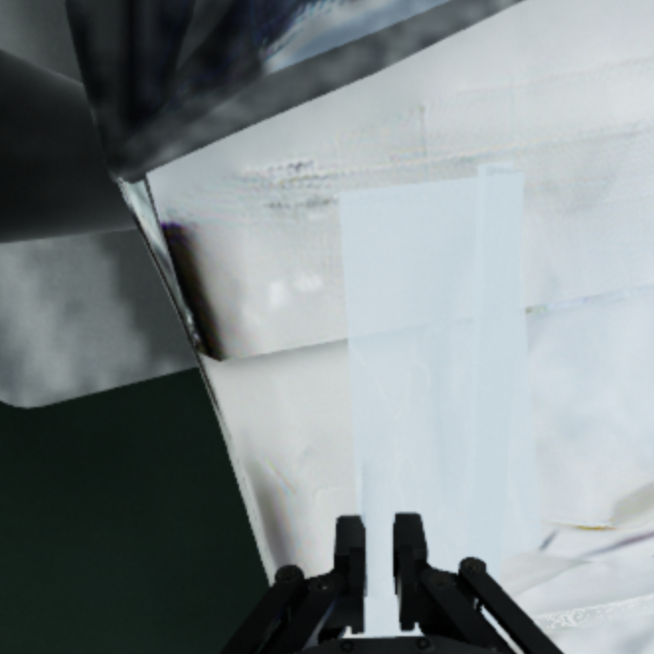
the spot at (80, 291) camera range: 28.9 inches
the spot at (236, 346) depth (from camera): 10.7 inches
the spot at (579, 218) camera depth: 9.8 inches
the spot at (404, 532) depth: 5.8 inches
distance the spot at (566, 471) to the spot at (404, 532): 6.4 inches
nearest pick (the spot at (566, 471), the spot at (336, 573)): the spot at (336, 573)
